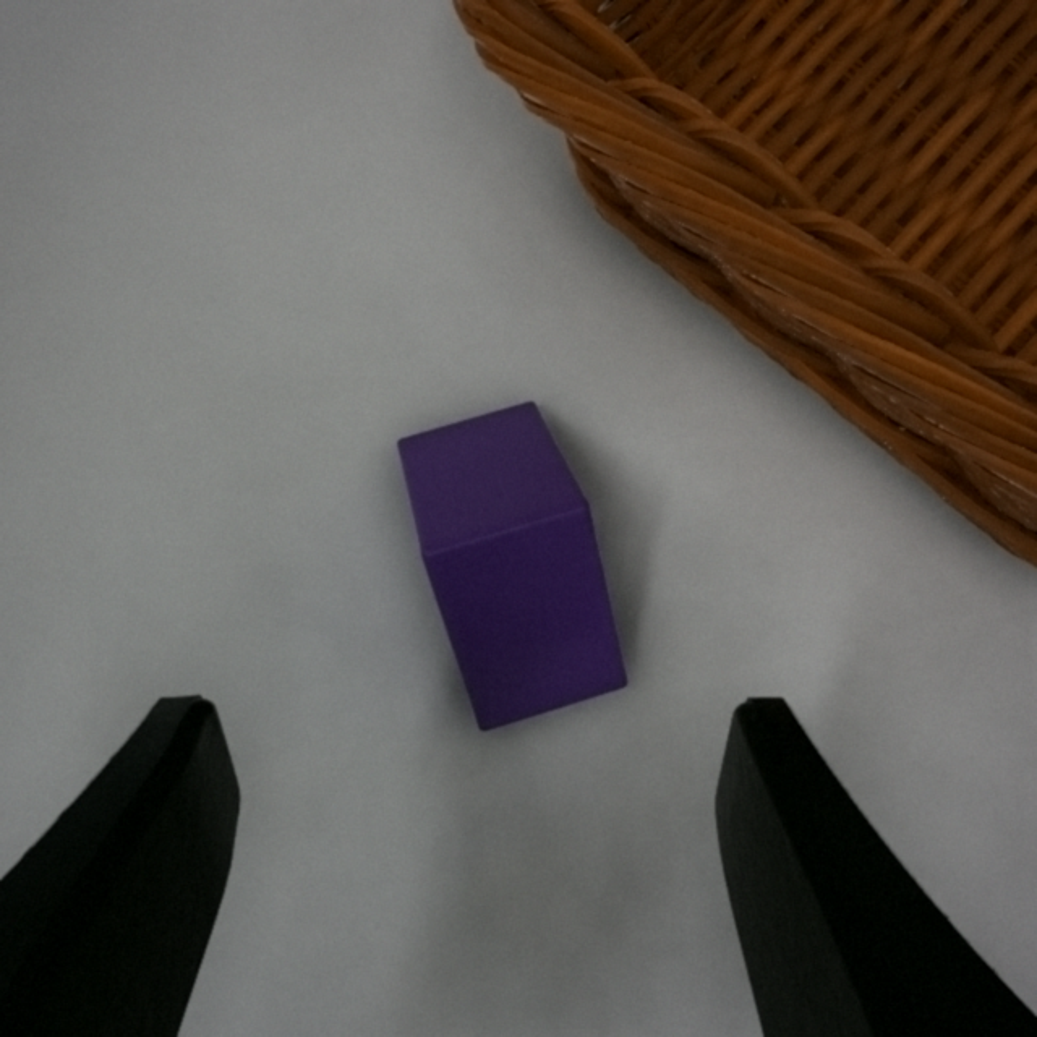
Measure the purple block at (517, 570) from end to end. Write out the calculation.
Physical span ~ 5.8 cm
Edge pixels: (469, 418), (561, 707)
Span in the image = sqrt((561 - 469)**2 + (707 - 418)**2) = 303 px
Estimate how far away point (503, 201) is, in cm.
18.0
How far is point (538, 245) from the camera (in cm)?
17.8
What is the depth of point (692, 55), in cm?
17.7
